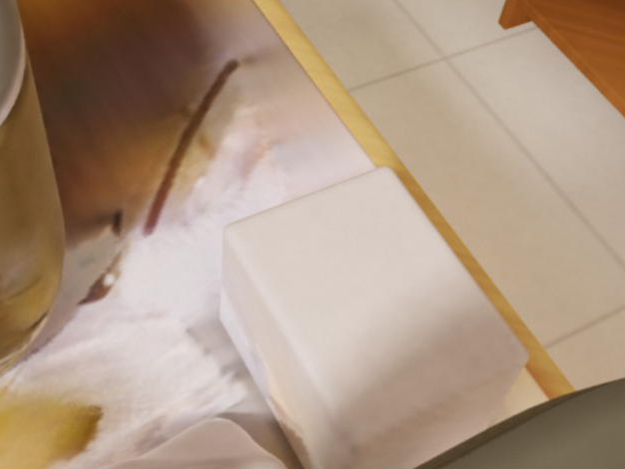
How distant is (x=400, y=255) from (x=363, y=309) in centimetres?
3.8

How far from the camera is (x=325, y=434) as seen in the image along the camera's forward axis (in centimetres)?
41.9

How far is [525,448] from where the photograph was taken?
0.591ft

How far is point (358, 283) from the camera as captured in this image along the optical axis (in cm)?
43.8

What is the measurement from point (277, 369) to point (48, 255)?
0.126 m

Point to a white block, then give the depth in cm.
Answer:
(341, 296), 43.2 cm

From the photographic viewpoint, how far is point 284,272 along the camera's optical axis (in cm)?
43.7

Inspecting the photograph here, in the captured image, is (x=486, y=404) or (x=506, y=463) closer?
(x=506, y=463)

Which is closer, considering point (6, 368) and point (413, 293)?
point (413, 293)

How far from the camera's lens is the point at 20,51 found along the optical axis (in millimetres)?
373

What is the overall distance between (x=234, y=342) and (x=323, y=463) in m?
0.099

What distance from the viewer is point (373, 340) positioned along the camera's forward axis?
16.55 inches

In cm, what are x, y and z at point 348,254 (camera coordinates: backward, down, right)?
(-44.7, 1.0, 1.8)

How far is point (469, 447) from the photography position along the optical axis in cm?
19.4

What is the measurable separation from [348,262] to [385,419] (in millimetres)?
83

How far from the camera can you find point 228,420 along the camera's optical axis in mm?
475

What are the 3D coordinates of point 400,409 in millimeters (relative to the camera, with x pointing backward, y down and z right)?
(-402, 77, 39)

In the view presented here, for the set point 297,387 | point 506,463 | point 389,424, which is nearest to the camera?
point 506,463
